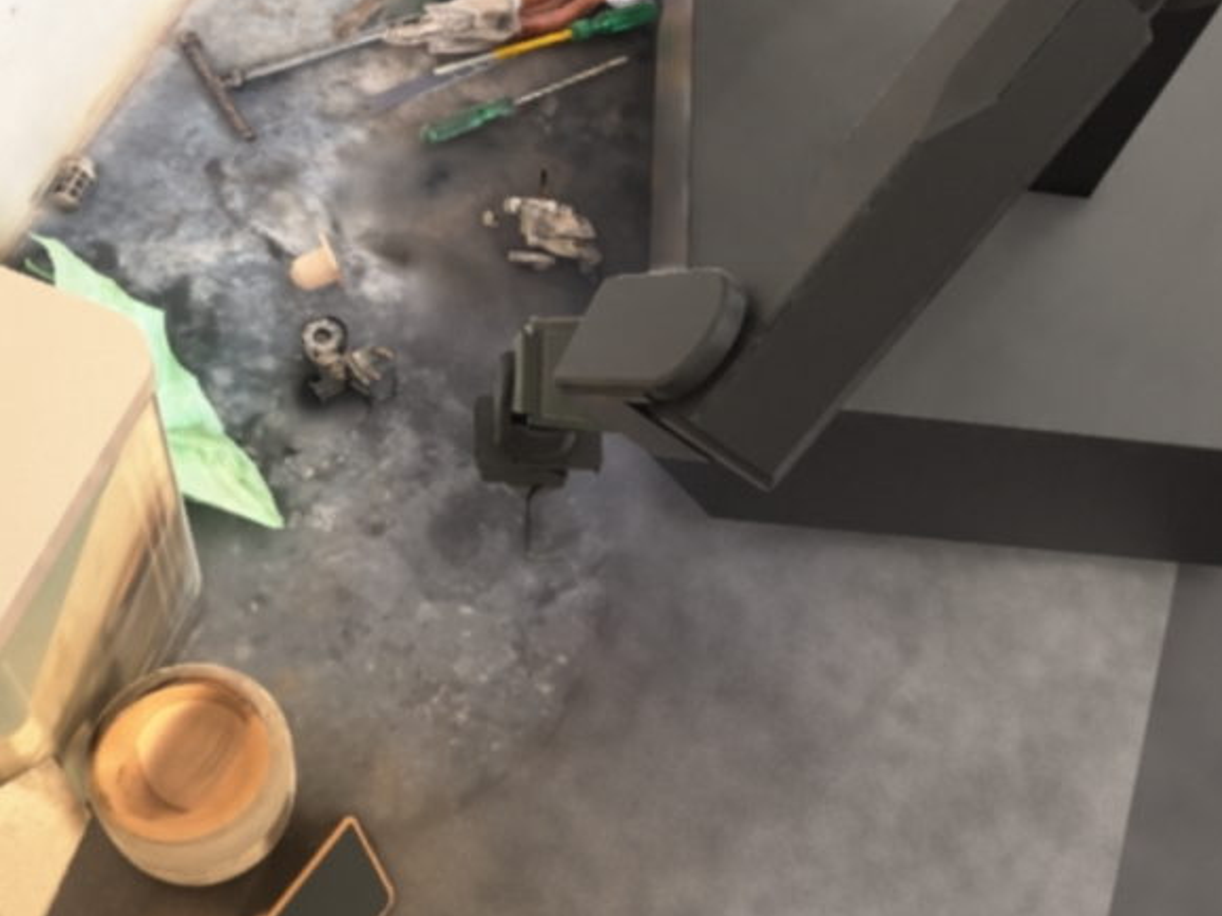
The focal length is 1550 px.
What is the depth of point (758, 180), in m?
1.253
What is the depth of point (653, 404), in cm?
90.0
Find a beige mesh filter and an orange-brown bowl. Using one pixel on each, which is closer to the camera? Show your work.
Beige mesh filter: at (79, 172), depth ≈ 140.3 cm
Orange-brown bowl: at (146, 788), depth ≈ 107.3 cm
Depths: 107.3 < 140.3
Closer: orange-brown bowl
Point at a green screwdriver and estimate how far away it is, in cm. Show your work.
Pixel: (573, 30)
Edges: (434, 71), (656, 8)
Size in the image = √((656 - 434)² + (71 - 8)²) = 231 px
Actual size ≈ 24.6 cm
Distance = focal length × actual size / size in the image = 1550 × 24.6 / 231 = 165.1 cm
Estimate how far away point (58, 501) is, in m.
0.909
